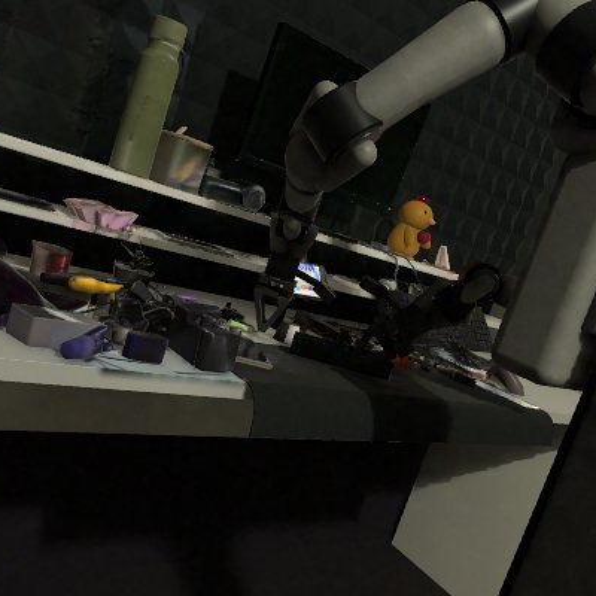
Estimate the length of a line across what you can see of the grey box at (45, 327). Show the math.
Actual span ≈ 11.4 cm
Opposite edges: (7, 322), (105, 336)
Apparent span = √((105 − 7)² + (336 − 322)²) = 99 px
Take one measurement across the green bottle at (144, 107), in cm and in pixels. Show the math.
Actual span ≈ 7.0 cm
Opposite edges: (126, 101), (166, 114)
Apparent span = √((166 − 126)² + (114 − 101)²) = 42 px
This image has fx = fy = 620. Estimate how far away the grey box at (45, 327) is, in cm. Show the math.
Depth = focal length × actual span ÷ apparent span = 620 × 11.4 ÷ 99 = 71.4 cm
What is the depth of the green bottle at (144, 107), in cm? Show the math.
Depth = focal length × actual span ÷ apparent span = 620 × 7.0 ÷ 42 = 103.3 cm
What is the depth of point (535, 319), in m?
0.751
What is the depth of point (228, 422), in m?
1.507
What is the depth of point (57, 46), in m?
1.119
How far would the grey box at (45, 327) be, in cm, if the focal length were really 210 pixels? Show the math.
Depth = focal length × actual span ÷ apparent span = 210 × 11.4 ÷ 99 = 24.2 cm
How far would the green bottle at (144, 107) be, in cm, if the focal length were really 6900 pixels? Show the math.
Depth = focal length × actual span ÷ apparent span = 6900 × 7.0 ÷ 42 = 1150.0 cm
